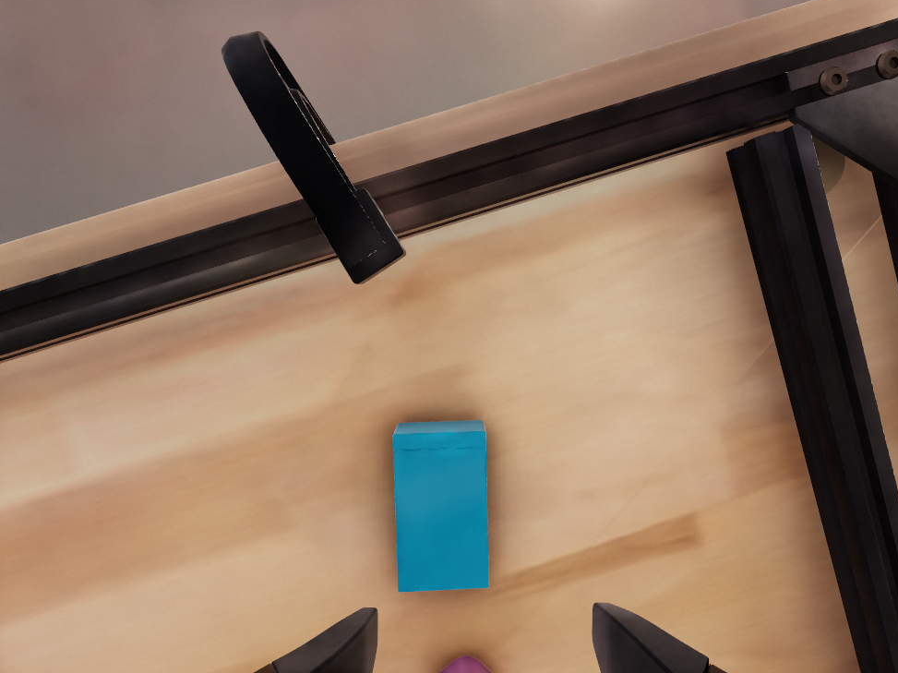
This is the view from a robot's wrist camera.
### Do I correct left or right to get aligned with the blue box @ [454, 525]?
Left.

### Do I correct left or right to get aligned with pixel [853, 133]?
Right.

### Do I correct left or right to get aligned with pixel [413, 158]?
Left.

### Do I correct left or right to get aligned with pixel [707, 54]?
Right.

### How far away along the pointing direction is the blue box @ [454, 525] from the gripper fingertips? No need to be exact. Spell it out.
Five centimetres.

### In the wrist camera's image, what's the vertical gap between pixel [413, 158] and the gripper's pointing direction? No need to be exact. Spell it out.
Up fourteen centimetres.

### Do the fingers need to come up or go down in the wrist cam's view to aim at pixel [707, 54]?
Up.

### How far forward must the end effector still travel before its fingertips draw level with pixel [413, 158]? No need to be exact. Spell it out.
Six centimetres.

